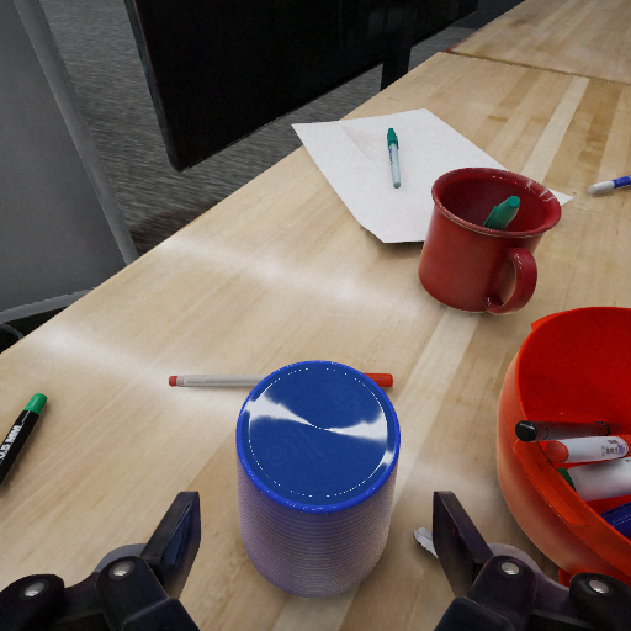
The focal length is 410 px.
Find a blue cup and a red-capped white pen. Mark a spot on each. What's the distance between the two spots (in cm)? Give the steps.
Blue cup: pixel (297, 456), depth ≈ 14.7 cm
Red-capped white pen: pixel (571, 450), depth ≈ 15.4 cm
Difference in the image plane ≈ 10.3 cm
Depth difference = 15.4 - 14.7 = 0.7 cm
Total distance = √(difference in the image plane² + depth difference²) = √(10.3² + 0.7²) = 10.3 cm
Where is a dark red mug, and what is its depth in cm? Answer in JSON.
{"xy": [487, 263], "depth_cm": 28.6}
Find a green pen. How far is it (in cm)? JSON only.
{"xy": [21, 433], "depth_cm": 24.1}
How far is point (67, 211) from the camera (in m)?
1.140
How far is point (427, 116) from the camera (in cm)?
58.4
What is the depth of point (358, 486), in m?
0.139
